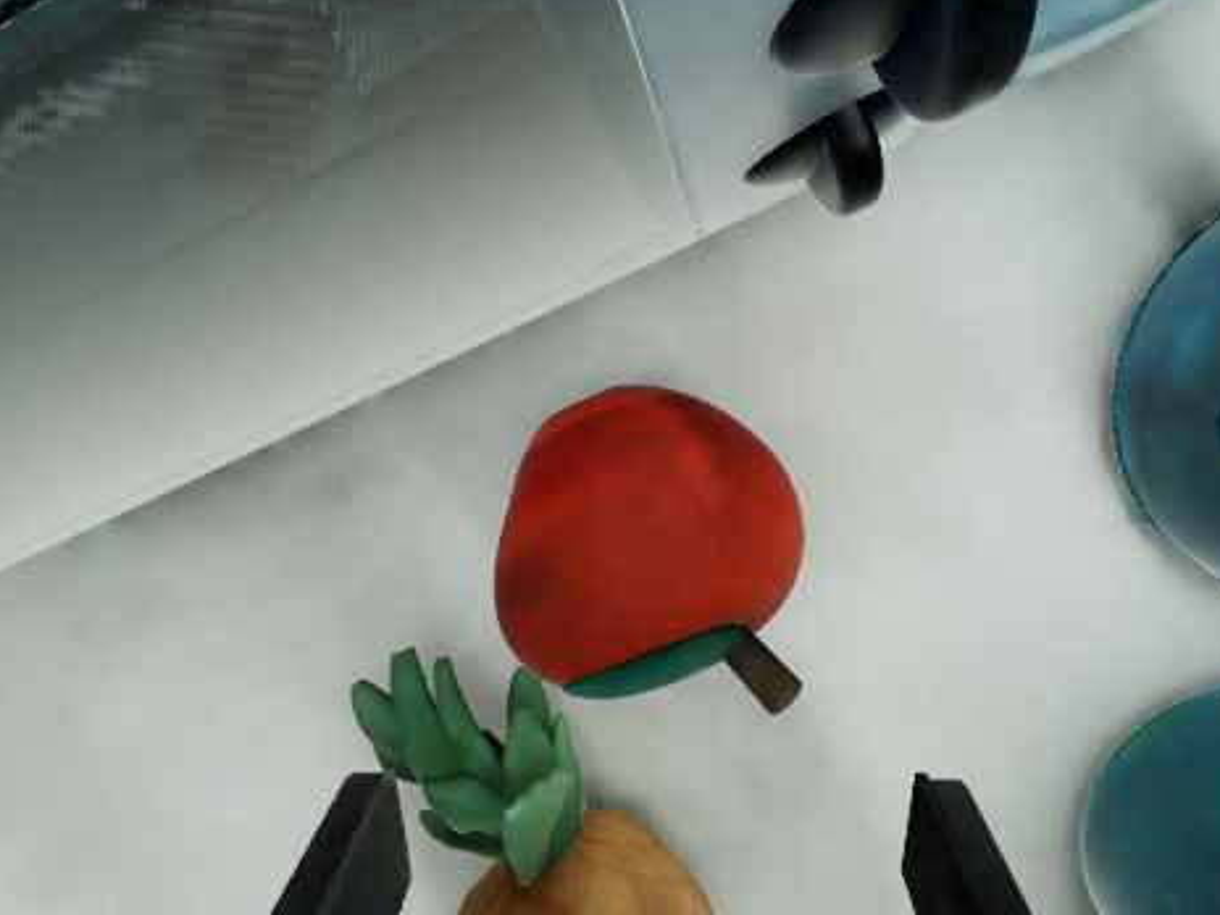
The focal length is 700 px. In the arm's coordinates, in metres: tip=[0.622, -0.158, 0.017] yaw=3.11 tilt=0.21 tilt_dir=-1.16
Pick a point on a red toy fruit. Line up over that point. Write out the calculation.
Red toy fruit: at (592, 595)
Going straight down, the gripper lands at: (673, 674)
Gap right in the image: about -0.016 m
Gap up in the image: about 0.024 m
Image right, in the arm's axes = (cos(yaw), sin(yaw)) = (cos(3.11), sin(3.11)) = (-1.000, 0.032)
Image up, in the arm's axes = (-sin(yaw), cos(yaw)) = (-0.032, -1.000)
Move = gap right * image right + gap up * image up = -0.016 * (-1.000, 0.032) + 0.024 * (-0.032, -1.000) = (0.015, -0.025) m
New position = tip + move = (0.622, -0.158) + (0.015, -0.025) = (0.637, -0.183) m
Distance to move = sqrt(0.015^2 + (-0.025)^2) = 0.029 m
Lined up already (within 0.02 m)? 0.029 >= 0.02, so no
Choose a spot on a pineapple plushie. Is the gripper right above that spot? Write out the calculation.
Pineapple plushie: at (537, 850)
Going straight down, the gripper lands at: (673, 674)
Gap right in the image: about -0.038 m
Gap up in the image: about -0.058 m
Image right, in the arm's axes = (cos(yaw), sin(yaw)) = (cos(3.11), sin(3.11)) = (-1.000, 0.032)
Image up, in the arm's axes = (-sin(yaw), cos(yaw)) = (-0.032, -1.000)
Move = gap right * image right + gap up * image up = -0.038 * (-1.000, 0.032) + (-0.058) * (-0.032, -1.000) = (0.040, 0.057) m
New position = tip + move = (0.622, -0.158) + (0.040, 0.057) = (0.662, -0.101) m
Distance to move = sqrt(0.040^2 + 0.057^2) = 0.070 m
Lined up (within 0.02 m)? 0.070 >= 0.02, so no
